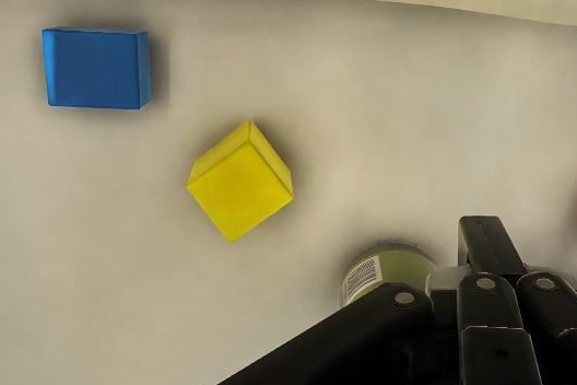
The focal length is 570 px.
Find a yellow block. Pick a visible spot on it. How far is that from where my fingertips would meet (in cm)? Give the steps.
Where the fingertips would meet: at (477, 245), depth ≈ 17.0 cm
Yellow block: at (224, 186), depth ≈ 21.9 cm
Forward = object depth - fingertip depth = 21.9 - 17.0 = 4.9 cm
Right of the fingertips ≈ -8.7 cm
Down from the fingertips ≈ -1.4 cm
Distance = √(forward² + right² + down²) = √(4.9² + (-8.7)² + (-1.4)²) = 10.1 cm
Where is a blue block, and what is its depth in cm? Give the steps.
Location: (106, 55)
Edge pixels: (96, 28), (96, 108)
Span in the image = 108 - 28 = 80 px
Actual span ≈ 3.0 cm
Distance = focal length · actual span / span in the image = 570 · 3.0 / 80 = 21.4 cm
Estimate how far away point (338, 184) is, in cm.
25.5
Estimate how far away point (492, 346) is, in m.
0.096
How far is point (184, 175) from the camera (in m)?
0.250
